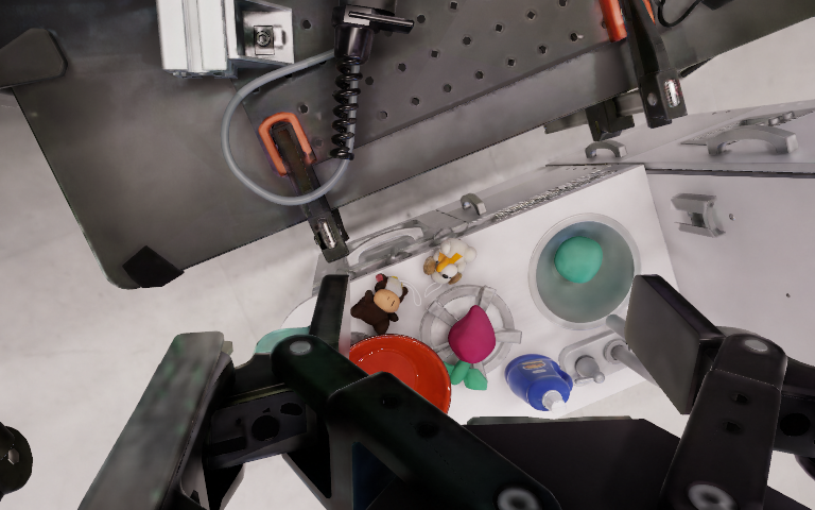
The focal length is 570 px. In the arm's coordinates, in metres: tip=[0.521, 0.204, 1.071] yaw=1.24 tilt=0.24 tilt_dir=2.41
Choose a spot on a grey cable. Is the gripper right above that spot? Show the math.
Grey cable: pixel (331, 53)
Where the gripper would land: (355, 178)
Error right in the picture ~ -0.045 m
Error up in the picture ~ 0.108 m
Picture right, in the arm's axes = (cos(yaw), sin(yaw)) = (cos(1.24), sin(1.24)) = (0.325, 0.946)
Picture up, in the arm's axes = (-sin(yaw), cos(yaw)) = (-0.946, 0.325)
Move = error right * picture right + error up * picture up = -0.045 * (0.325, 0.946) + 0.108 * (-0.946, 0.325) = (-0.117, -0.007) m
Goal = tip + move = (0.521, 0.204) + (-0.117, -0.007) = (0.404, 0.197) m
Length of the move = sqrt((-0.117)**2 + (-0.007)**2) = 0.117 m
Lined up (within 0.02 m)? 0.117 >= 0.02, so no
